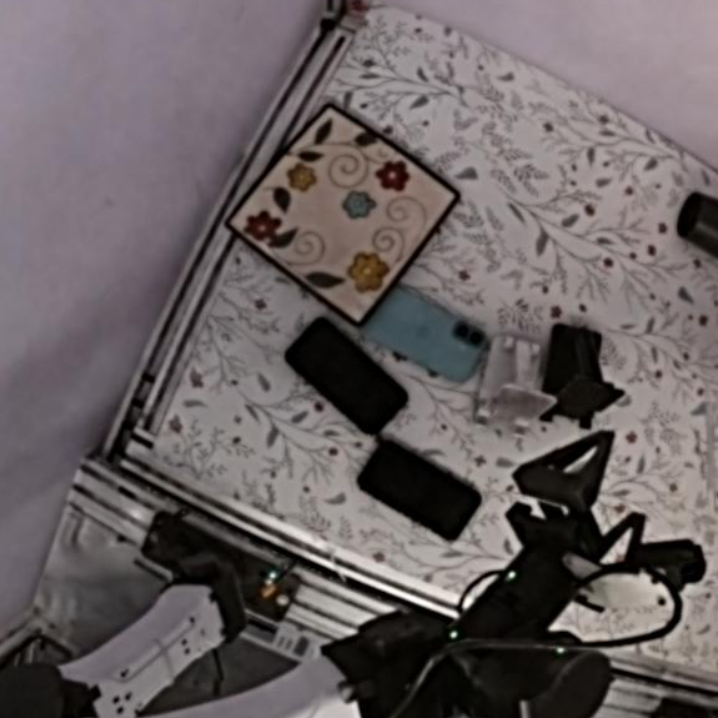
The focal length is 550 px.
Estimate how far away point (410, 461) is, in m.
0.644
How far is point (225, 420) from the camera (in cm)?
65.9
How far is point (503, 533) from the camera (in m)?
0.650
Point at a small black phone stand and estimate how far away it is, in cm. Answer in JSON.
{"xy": [586, 385], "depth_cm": 56.2}
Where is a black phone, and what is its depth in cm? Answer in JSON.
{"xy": [347, 383], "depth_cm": 65.1}
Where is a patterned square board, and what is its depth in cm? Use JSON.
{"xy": [377, 217], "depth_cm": 66.4}
